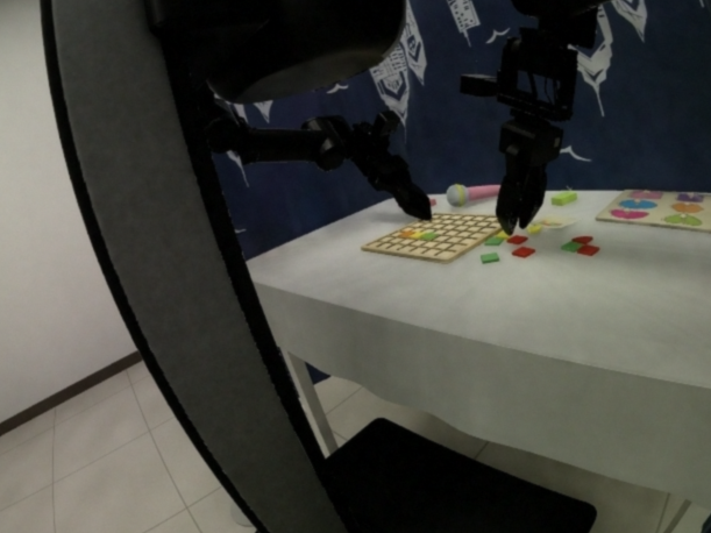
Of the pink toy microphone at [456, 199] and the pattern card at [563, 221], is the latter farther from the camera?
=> No
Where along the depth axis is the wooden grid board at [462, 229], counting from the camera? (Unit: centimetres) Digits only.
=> 64
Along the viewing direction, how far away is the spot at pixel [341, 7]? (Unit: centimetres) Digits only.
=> 23
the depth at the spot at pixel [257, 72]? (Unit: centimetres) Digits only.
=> 28
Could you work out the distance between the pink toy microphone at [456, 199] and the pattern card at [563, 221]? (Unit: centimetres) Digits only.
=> 28
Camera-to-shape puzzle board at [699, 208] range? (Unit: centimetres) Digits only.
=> 41
